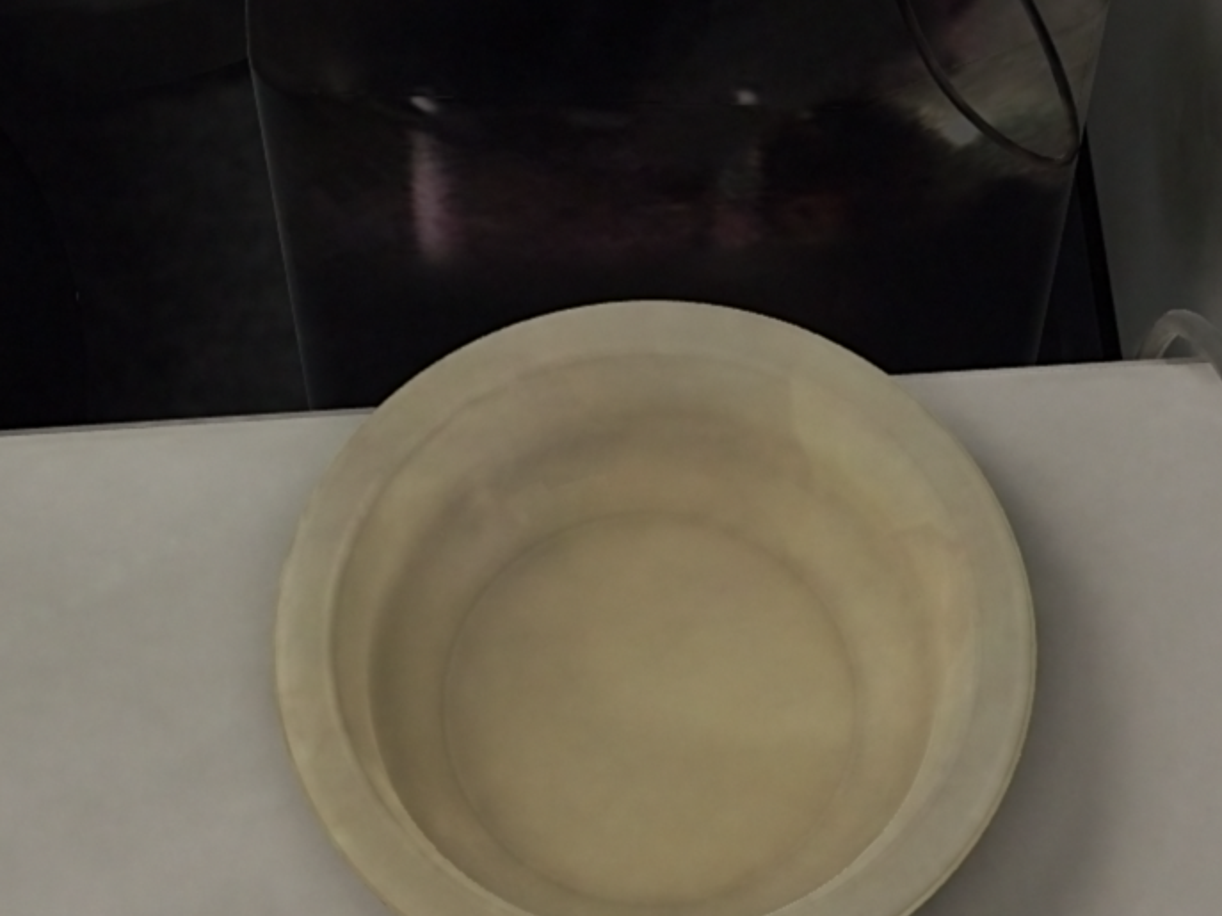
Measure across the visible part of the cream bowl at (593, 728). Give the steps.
True size ≈ 15.9 cm
Opposite edges: (272, 653), (1037, 653)
Apparent size = 1037 - 272 = 765 px
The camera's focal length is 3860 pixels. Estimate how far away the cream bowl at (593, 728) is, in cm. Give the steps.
Depth = focal length × true size / apparent size = 3860 × 15.9 / 765 = 80.2 cm
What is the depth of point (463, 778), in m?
0.836
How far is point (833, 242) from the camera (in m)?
1.326
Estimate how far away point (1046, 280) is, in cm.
142.1
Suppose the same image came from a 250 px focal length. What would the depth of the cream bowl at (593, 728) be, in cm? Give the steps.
Depth = focal length × true size / apparent size = 250 × 15.9 / 765 = 5.2 cm
